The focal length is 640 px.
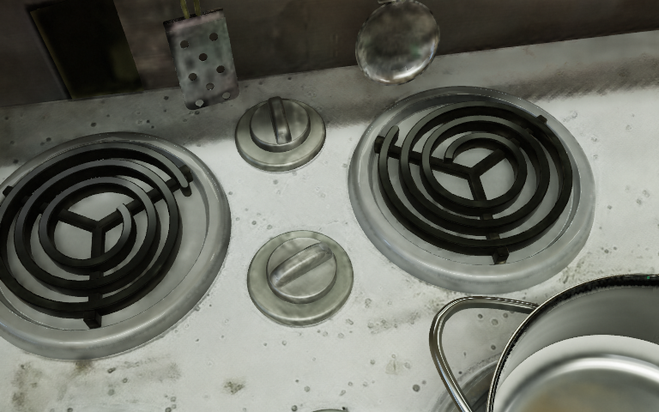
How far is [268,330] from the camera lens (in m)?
0.312

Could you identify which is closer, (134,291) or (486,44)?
(134,291)

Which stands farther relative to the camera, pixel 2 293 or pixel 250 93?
pixel 250 93

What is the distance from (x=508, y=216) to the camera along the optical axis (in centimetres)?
32.7

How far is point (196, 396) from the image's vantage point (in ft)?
0.966

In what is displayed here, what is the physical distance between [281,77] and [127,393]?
211 mm

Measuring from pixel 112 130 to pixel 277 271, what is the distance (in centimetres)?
14.9

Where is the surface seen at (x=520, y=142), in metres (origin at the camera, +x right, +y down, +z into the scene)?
(0.107, -0.036, 0.361)

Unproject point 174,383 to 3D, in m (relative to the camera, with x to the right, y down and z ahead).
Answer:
(-0.072, 0.082, 0.298)

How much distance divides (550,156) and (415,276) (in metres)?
0.109

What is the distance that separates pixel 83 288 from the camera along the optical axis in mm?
307

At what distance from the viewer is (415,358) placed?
304 mm

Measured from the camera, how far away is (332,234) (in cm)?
34.2

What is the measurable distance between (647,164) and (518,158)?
81 millimetres

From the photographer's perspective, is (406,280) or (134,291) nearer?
(134,291)

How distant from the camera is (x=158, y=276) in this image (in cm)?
31.4

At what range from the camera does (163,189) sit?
33.9 cm
